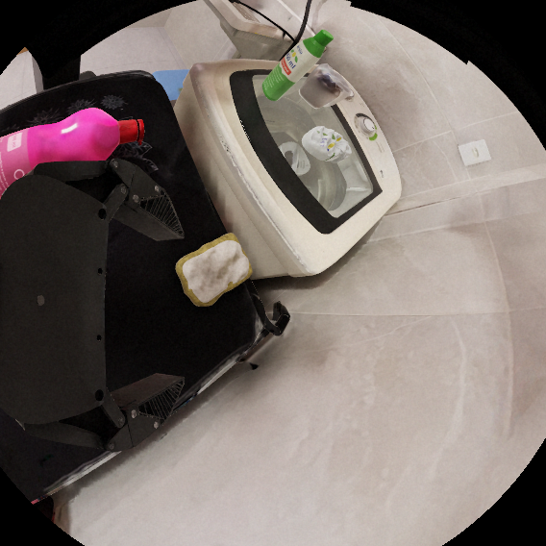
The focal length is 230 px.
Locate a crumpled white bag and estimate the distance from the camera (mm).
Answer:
(325,145), 439 mm

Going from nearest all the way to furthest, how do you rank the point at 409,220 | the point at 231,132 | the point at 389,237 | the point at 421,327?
1. the point at 421,327
2. the point at 231,132
3. the point at 409,220
4. the point at 389,237

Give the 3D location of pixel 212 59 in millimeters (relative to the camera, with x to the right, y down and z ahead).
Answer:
(-371, -1393, 962)

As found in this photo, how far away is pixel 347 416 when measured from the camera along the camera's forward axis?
8.45 inches

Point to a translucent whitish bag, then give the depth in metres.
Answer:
(323, 83), 0.409 metres

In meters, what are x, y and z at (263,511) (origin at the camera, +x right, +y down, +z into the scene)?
(-0.005, 0.232, 0.131)

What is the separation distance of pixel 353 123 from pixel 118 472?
106.0 centimetres

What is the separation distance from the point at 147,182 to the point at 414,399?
31.1 centimetres

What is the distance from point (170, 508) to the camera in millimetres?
142

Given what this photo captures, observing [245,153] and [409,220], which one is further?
[409,220]

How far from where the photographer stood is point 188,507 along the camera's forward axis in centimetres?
14.5

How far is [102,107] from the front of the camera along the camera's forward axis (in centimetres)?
18.4

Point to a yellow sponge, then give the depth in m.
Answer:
(206, 267), 0.250 m

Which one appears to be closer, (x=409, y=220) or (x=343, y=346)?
(x=343, y=346)

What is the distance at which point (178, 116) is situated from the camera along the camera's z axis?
1.508ft

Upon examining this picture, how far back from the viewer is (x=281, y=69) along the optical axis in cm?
34.1

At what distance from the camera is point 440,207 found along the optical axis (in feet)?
1.71

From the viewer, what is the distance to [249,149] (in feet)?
1.33

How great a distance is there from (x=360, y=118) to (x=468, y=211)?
1.532 ft

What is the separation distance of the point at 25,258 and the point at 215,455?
0.31 metres
